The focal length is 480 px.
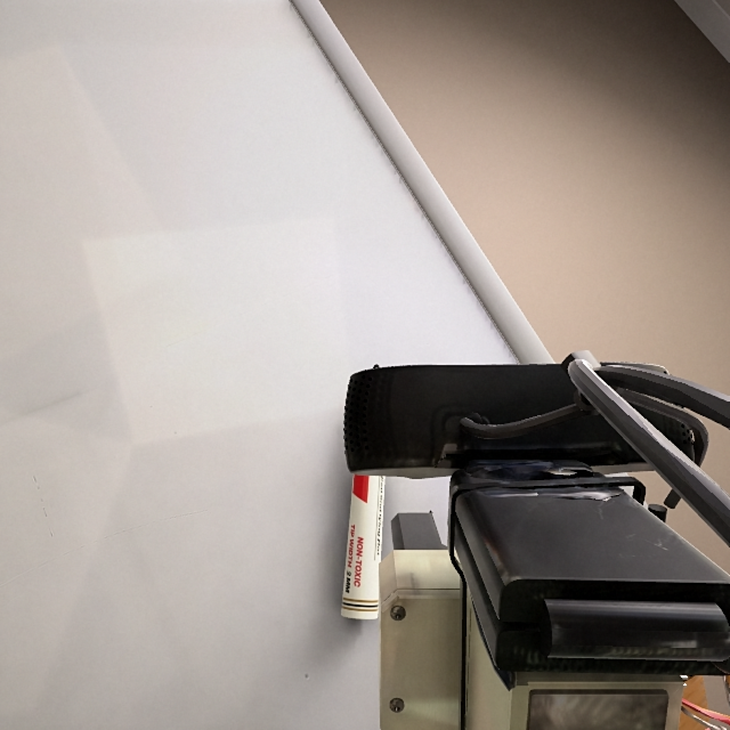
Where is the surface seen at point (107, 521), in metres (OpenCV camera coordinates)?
(-0.123, 0.075, 0.231)

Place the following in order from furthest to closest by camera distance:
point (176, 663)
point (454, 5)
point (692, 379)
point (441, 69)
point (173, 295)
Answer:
1. point (454, 5)
2. point (441, 69)
3. point (692, 379)
4. point (173, 295)
5. point (176, 663)

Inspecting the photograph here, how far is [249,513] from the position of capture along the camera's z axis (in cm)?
24.2

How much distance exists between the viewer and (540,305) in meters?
1.21

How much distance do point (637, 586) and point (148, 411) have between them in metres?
0.23

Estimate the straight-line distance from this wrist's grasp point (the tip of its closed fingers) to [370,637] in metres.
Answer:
0.07

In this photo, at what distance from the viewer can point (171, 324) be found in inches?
10.53

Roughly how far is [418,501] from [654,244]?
1385mm

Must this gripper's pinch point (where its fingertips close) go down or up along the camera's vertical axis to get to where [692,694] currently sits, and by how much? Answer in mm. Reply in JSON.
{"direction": "down", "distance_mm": 104}

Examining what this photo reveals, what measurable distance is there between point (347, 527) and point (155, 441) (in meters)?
0.11

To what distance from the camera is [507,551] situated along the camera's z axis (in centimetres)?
8.6

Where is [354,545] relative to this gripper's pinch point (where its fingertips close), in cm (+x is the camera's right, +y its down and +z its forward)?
(-0.2, 1.7, 4.0)

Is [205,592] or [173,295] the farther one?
[173,295]

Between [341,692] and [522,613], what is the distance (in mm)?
186

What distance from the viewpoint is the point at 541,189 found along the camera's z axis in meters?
1.33

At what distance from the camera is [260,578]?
233 millimetres

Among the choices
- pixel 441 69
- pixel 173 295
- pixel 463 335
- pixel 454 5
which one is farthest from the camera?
pixel 454 5

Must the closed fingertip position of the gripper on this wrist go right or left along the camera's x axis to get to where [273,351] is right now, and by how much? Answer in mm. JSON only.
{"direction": "left", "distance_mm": 49}

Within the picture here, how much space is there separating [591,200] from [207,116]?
130.4 cm

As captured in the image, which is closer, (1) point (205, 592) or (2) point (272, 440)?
(1) point (205, 592)

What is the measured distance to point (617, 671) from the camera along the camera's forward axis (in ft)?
0.26

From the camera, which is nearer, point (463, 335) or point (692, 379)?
point (463, 335)

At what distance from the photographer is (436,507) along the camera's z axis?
25.8 cm

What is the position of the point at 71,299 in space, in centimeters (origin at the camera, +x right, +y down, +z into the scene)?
(-16.0, -3.6, 26.3)

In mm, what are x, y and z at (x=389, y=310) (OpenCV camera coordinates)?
(15, -33, 292)

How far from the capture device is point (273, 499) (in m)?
0.25
